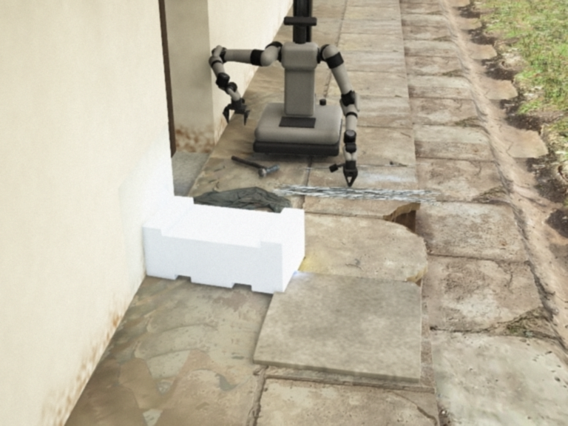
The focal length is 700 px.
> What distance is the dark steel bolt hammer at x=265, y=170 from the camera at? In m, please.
3.82
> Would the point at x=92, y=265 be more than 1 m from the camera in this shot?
yes
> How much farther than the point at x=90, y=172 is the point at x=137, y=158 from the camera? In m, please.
0.47
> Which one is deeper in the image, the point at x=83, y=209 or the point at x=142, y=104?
point at x=142, y=104
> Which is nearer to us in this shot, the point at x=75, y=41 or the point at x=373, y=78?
point at x=75, y=41
